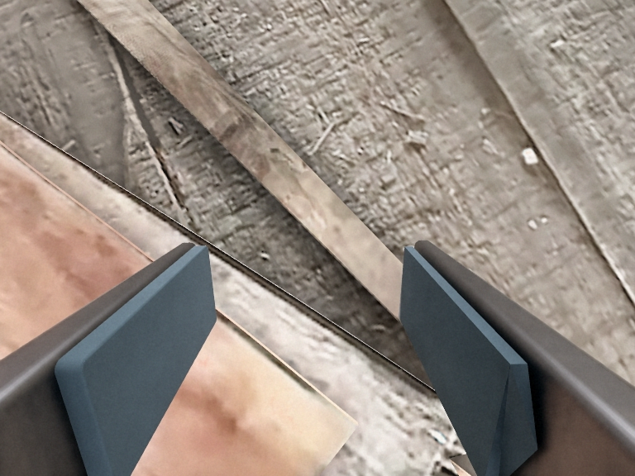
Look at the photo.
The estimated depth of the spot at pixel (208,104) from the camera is 166 mm.
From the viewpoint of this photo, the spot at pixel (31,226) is 126 mm away.
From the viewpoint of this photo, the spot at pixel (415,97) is 183 mm away.
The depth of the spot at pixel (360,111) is 182 mm.
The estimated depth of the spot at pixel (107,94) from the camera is 173 mm.
